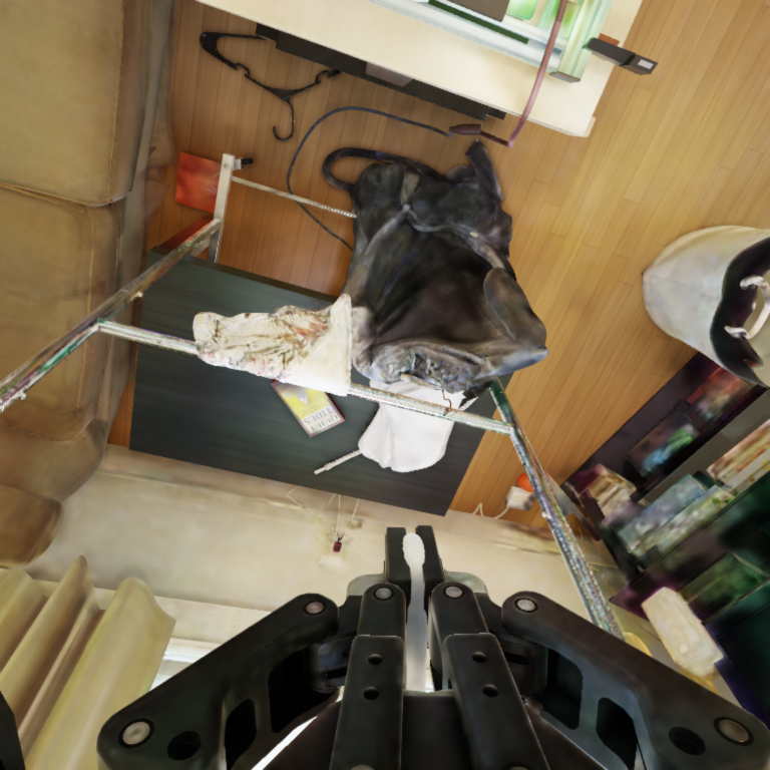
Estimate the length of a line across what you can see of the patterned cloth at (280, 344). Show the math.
Real size ≈ 26.0 cm
Edge pixels: (196, 344), (351, 344)
Size in pixels = 351 - 196 = 155 px
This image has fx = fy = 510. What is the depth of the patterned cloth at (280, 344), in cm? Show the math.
Depth = focal length · real size / size in pixels = 510 · 26.0 / 155 = 85.5 cm
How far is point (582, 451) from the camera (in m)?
1.98
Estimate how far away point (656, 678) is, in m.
0.11
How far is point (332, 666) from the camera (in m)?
0.13
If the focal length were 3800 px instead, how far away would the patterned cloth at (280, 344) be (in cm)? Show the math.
Depth = focal length · real size / size in pixels = 3800 · 26.0 / 155 = 637.4 cm
